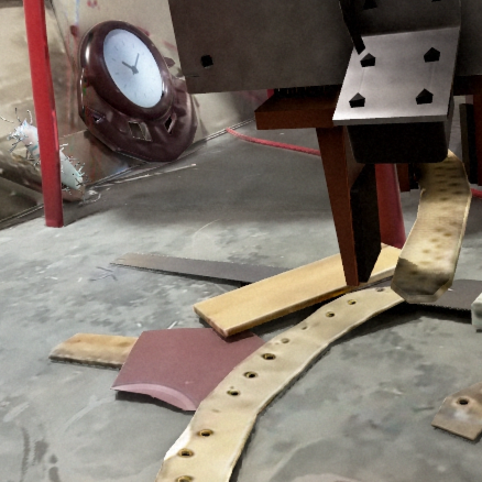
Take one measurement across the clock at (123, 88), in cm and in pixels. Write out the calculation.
Physical size ≈ 29.2 cm
Edges: (78, 45), (186, 149)
Apparent size = sqrt((186 - 78)^2 + (149 - 45)^2) = 150 px
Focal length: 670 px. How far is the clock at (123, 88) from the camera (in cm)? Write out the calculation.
Distance = focal length * physical size / apparent size = 670 * 29.2 / 150 = 130.4 cm
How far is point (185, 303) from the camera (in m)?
0.64
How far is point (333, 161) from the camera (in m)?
0.22
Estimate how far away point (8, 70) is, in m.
1.08
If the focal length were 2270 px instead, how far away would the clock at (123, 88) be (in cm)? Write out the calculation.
Distance = focal length * physical size / apparent size = 2270 * 29.2 / 150 = 441.9 cm
